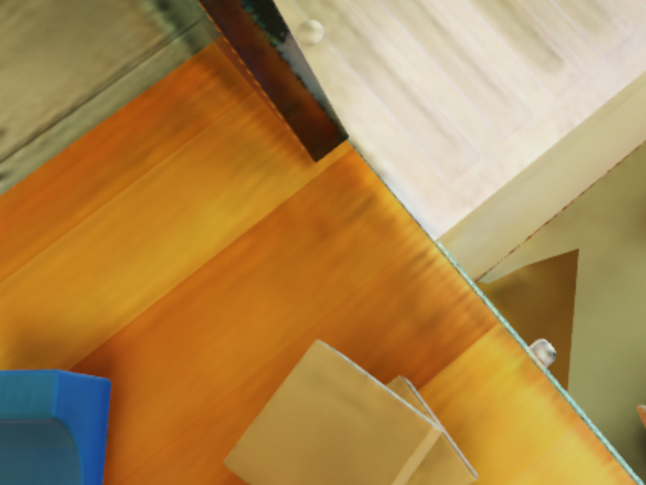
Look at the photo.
what depth is the blue arch at (x=58, y=426) at
A rough figure will do.
Answer:
8 inches
the spot at (x=38, y=63) further from lens than the wooden cube at (x=346, y=475)
Answer:
yes
From where the camera is, is the spot at (x=81, y=343) the more distant one compared to the spot at (x=620, y=339)?
Answer:
no
What distance separates the spot at (x=265, y=398) from the camera? A rough figure will do.
Answer:
9 inches
What's the distance to the spot at (x=332, y=255) from the camera position? A rough figure will do.
Answer:
9 inches
From the camera, how far is the spot at (x=172, y=119)? A rough figure will do.
Answer:
10 inches
How far is the wooden cube at (x=346, y=475) from the blue arch at (x=58, y=426)? A rough figure will do.
Answer:
3 inches
What's the range from the camera to the spot at (x=433, y=391)? A rough figure will do.
Answer:
9 inches
